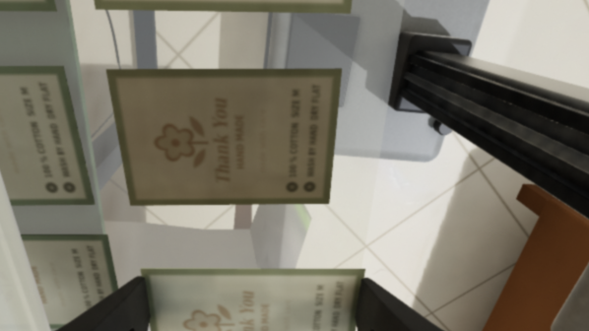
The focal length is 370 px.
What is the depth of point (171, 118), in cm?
10.4
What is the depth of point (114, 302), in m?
0.088
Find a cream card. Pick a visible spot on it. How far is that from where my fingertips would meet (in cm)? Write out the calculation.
Where the fingertips would meet: pixel (253, 294), depth ≈ 11.2 cm
Cream card: pixel (205, 144), depth ≈ 10.8 cm
Ahead = object depth - fingertip depth = 10.8 - 11.2 = -0.4 cm
Right of the fingertips ≈ -1.4 cm
Down from the fingertips ≈ -4.5 cm
Total distance = √(ahead² + right² + down²) = √((-0.4)² + (-1.4)² + (-4.5)²) = 4.7 cm
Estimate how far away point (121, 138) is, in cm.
10.7
